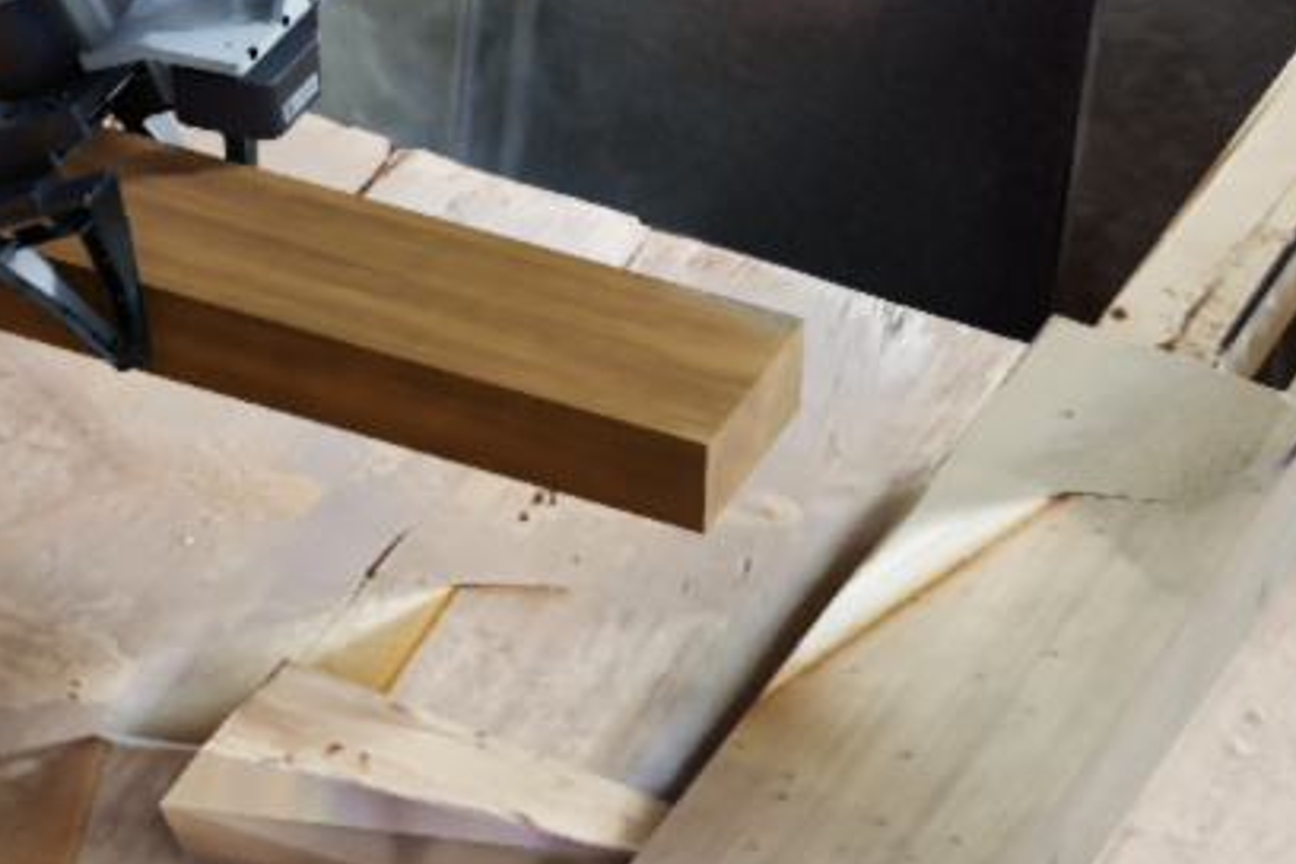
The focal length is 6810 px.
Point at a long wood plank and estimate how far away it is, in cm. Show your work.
Pixel: (1091, 652)
Edges: (924, 480), (1206, 697)
Apparent span = sqrt((1206 - 924)^2 + (697 - 480)^2) = 356 px
Actual span ≈ 12.6 cm
Depth = focal length * actual span / apparent span = 6810 * 12.6 / 356 = 241.0 cm
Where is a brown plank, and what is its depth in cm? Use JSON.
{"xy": [370, 331], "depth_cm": 236.3}
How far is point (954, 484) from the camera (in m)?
2.42
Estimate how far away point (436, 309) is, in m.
2.38
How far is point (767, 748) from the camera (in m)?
2.30
